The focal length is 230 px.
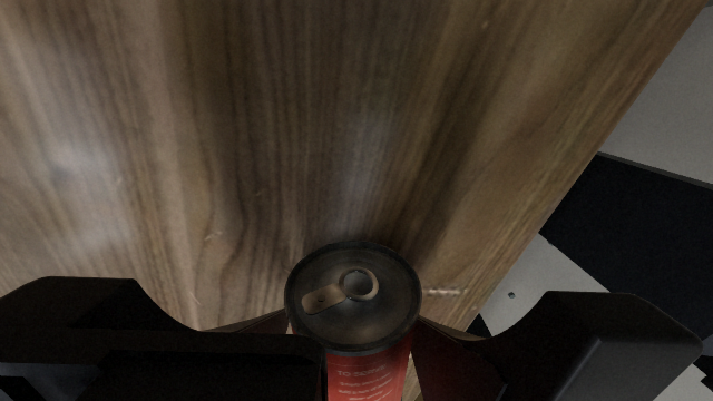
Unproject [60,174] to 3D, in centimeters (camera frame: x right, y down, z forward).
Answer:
(-15.6, -1.4, 12.0)

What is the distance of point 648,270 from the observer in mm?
251

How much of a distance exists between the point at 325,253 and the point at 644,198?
37.5cm

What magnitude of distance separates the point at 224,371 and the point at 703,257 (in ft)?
1.295

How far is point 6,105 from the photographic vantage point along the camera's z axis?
10.4 cm

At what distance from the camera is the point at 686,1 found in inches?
3.62

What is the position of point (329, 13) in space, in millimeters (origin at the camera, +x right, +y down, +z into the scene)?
(-11, -75, 91)

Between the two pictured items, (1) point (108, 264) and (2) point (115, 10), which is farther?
(1) point (108, 264)

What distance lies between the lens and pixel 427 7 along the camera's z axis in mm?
91

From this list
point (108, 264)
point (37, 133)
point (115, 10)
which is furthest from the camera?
point (108, 264)

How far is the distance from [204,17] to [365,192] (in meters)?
0.102

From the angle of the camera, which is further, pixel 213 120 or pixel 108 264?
pixel 108 264

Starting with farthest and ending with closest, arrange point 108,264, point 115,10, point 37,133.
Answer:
1. point 108,264
2. point 37,133
3. point 115,10

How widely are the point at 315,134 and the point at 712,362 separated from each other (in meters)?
0.430

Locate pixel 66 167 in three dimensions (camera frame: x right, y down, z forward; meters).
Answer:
(-0.151, -0.017, 0.119)

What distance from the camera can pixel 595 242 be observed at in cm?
30.4

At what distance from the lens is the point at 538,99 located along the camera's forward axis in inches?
4.25

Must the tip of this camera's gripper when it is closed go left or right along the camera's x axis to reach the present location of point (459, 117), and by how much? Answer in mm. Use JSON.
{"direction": "right", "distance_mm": 56}

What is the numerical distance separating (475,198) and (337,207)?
80mm

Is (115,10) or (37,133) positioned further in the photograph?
(37,133)

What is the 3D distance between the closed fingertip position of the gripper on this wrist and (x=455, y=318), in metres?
0.094

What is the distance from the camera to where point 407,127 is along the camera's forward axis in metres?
0.113

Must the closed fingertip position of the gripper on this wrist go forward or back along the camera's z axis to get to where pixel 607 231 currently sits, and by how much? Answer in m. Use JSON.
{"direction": "forward", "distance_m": 0.147}

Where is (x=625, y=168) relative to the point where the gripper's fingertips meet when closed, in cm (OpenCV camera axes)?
(34.4, -11.4, 14.1)

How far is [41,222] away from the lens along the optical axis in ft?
0.438

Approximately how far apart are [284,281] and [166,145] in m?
0.106

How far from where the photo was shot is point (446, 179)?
126 millimetres
